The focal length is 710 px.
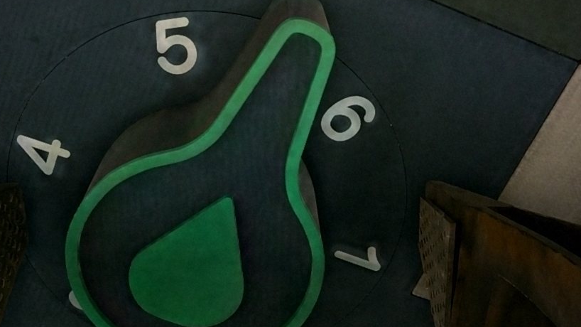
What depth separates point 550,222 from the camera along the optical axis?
0.096m

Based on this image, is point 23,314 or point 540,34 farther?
point 23,314

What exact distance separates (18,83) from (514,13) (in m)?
0.085

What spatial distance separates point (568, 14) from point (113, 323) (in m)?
0.092

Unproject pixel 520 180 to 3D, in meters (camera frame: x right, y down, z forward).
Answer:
(0.042, 0.003, 0.133)

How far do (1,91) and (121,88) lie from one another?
0.021 m

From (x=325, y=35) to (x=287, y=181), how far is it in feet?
0.076

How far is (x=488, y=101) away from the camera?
12.6cm

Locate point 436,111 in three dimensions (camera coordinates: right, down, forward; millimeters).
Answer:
(26, -9, 127)

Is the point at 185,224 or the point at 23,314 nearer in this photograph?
the point at 185,224

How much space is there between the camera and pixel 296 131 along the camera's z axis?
105 mm

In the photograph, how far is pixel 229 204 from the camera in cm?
11.0

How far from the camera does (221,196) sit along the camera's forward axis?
11.0 centimetres

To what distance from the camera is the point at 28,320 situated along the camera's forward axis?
14.5 centimetres

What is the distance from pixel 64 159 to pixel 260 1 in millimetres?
46

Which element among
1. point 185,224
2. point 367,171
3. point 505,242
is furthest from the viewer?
point 367,171

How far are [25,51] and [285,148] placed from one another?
0.049 metres

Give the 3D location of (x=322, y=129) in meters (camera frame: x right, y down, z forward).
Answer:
(0.006, -0.006, 0.128)

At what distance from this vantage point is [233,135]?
0.106 metres

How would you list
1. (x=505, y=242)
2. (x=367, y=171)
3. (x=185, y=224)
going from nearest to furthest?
(x=505, y=242) → (x=185, y=224) → (x=367, y=171)

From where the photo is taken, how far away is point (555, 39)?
0.398ft

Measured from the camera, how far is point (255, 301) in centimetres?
11.9

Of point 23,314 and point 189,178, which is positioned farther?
point 23,314
